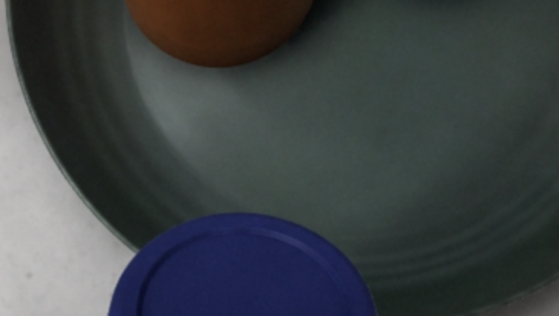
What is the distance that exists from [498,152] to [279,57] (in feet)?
0.297

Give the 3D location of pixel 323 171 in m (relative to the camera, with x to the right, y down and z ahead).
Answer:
(0.017, 0.005, 0.294)

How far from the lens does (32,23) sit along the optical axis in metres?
0.279

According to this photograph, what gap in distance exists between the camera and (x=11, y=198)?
29.3 centimetres

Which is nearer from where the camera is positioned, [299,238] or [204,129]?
[299,238]

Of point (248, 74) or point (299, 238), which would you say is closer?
point (299, 238)

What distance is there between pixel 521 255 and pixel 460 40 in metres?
0.085

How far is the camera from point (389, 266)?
11.28 inches

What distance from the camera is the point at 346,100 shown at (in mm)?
298

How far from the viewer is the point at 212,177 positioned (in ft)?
0.961

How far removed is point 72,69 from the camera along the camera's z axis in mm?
287

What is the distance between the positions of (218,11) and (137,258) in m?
0.124

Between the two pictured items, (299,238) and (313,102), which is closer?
(299,238)

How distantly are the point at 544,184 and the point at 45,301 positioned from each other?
0.638 feet

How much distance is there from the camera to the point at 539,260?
0.903 feet

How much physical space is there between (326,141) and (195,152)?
1.99 inches

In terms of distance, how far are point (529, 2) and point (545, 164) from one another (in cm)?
6.3

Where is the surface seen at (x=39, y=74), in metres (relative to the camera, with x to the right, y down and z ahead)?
(-0.088, -0.031, 0.275)

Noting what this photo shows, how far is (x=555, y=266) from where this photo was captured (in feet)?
0.878

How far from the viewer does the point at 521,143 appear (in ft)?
0.988

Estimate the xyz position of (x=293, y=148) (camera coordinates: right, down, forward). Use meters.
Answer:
(0.005, -0.004, 0.295)
